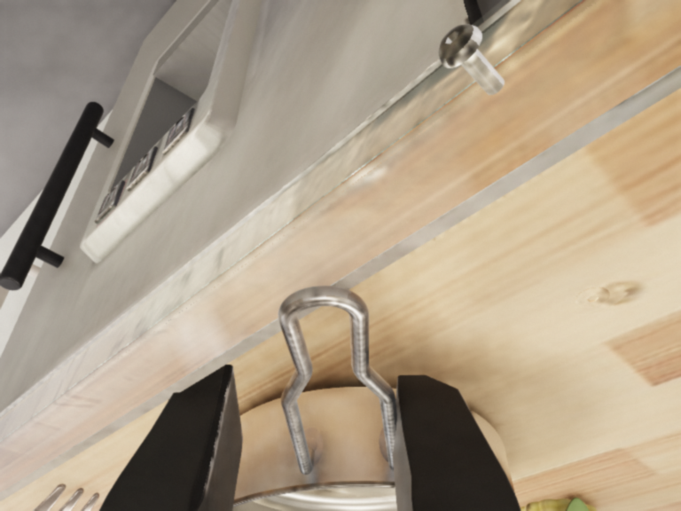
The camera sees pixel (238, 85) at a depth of 25.8 centimeters.
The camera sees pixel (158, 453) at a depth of 9.6 centimeters.
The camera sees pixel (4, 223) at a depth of 83.2 centimeters.
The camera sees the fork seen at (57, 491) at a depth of 20.1 centimeters.
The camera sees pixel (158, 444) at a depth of 9.8 centimeters.
